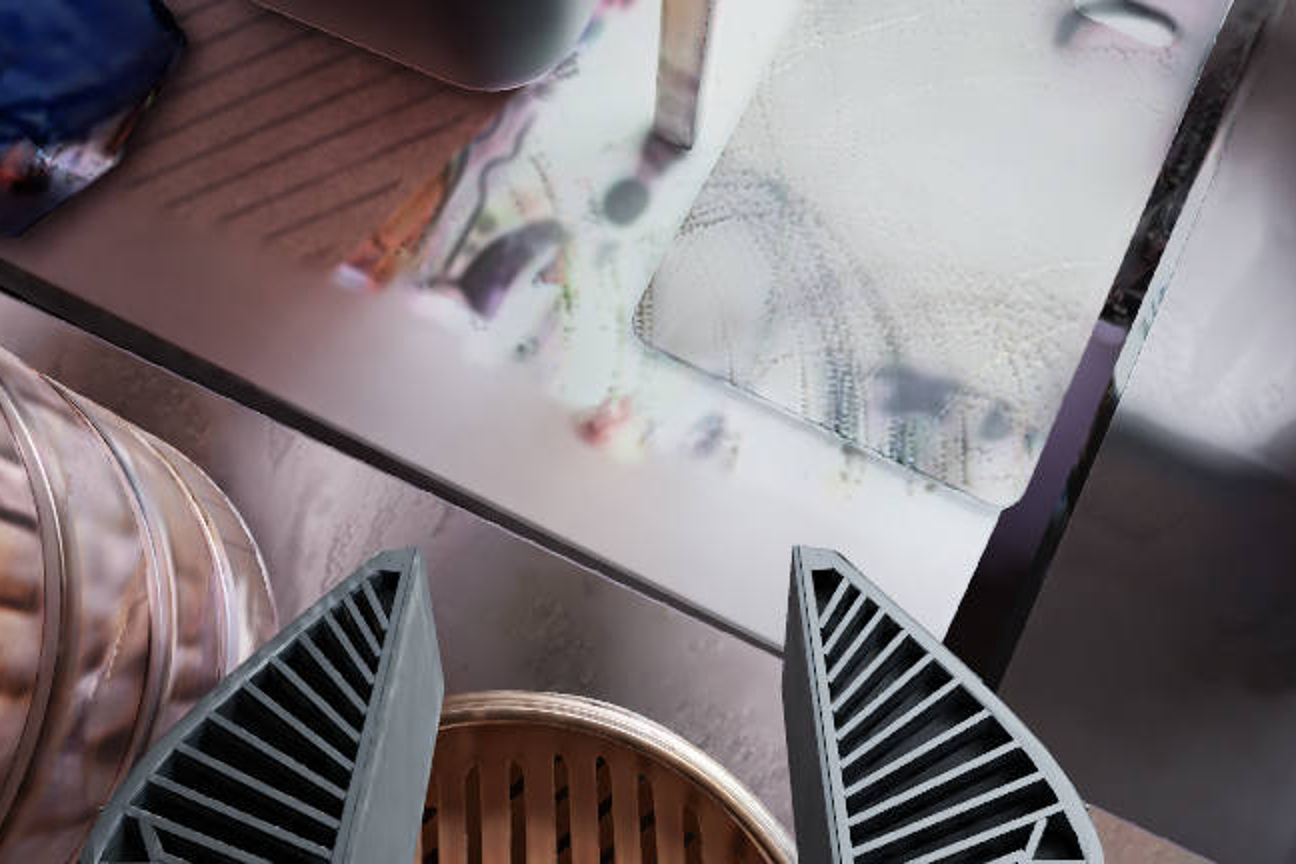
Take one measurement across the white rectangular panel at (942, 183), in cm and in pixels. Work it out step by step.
Real size ≈ 23.1 cm
Edge pixels: (750, 103), (1122, 259)
Size in the image = sqrt((1122 - 750)^2 + (259 - 103)^2) = 403 px
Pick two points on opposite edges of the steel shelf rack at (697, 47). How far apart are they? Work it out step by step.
Real size ≈ 3.1 cm
Edge pixels: (656, 71), (713, 75)
Size in the image = sqrt((713 - 656)^2 + (75 - 71)^2) = 57 px
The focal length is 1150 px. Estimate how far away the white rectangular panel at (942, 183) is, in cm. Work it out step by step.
Distance from the camera = focal length * real size / size in the image = 1150 * 23.1 / 403 = 65.9 cm
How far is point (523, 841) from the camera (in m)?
0.420
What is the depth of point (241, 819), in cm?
10.7
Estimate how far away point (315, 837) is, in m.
0.109
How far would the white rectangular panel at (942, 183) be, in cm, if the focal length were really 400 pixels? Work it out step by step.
Distance from the camera = focal length * real size / size in the image = 400 * 23.1 / 403 = 22.9 cm
